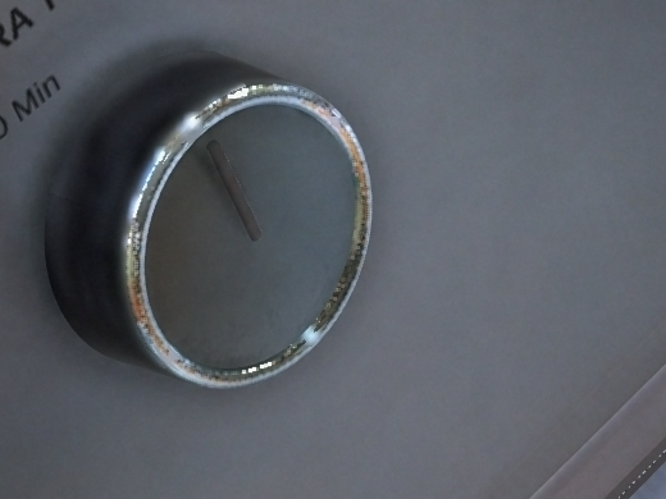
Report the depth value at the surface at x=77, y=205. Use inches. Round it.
19 inches
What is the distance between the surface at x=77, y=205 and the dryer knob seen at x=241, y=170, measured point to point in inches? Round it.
1 inch
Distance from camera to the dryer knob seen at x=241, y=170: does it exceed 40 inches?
no
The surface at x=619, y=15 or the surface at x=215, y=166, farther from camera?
the surface at x=619, y=15
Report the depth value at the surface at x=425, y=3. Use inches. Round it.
21 inches
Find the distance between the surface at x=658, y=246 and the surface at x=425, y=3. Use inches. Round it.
3 inches
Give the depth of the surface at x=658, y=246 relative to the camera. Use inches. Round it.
23 inches
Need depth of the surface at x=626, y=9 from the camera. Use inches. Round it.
22 inches
